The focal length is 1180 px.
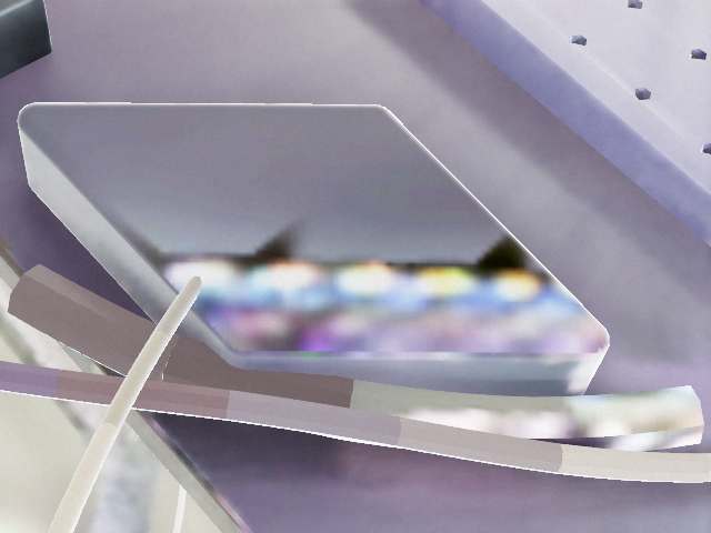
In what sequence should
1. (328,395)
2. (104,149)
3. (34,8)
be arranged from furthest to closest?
(34,8), (104,149), (328,395)

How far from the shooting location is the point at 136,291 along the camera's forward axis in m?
0.29

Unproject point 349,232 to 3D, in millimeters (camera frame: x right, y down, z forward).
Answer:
(-1, -8, 284)

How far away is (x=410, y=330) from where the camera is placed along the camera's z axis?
270 millimetres

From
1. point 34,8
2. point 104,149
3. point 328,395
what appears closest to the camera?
point 328,395

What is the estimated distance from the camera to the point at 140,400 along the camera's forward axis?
258 millimetres

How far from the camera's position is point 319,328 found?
268 millimetres

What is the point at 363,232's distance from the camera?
0.28 m

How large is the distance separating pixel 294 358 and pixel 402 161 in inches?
2.43

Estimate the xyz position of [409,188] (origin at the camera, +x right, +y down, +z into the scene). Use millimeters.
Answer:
(13, -19, 293)

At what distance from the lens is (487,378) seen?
11.00 inches

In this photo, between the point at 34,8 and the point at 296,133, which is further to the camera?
the point at 34,8

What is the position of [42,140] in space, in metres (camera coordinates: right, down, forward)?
(-0.077, -0.031, 0.292)

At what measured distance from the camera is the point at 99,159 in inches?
11.39

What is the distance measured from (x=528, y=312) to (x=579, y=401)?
2.4 centimetres

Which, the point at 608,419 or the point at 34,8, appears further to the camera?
the point at 34,8

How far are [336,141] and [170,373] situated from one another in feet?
0.24

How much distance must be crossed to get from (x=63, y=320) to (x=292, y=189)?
0.06 m

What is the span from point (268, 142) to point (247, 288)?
0.04 meters

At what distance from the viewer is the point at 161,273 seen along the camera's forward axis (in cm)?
27.5

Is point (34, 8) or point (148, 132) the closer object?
point (148, 132)

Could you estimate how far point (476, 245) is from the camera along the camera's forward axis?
0.28 metres
